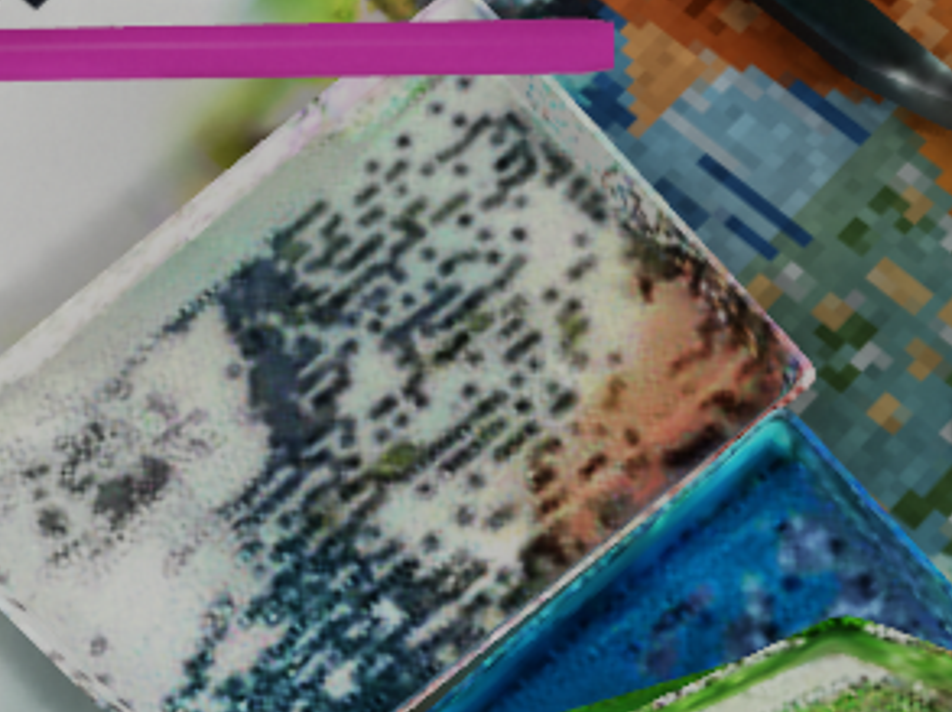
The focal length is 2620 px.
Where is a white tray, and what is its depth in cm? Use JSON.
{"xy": [284, 408], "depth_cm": 40.4}
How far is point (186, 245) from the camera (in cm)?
41.4
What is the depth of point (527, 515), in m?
0.394
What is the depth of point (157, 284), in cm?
41.3
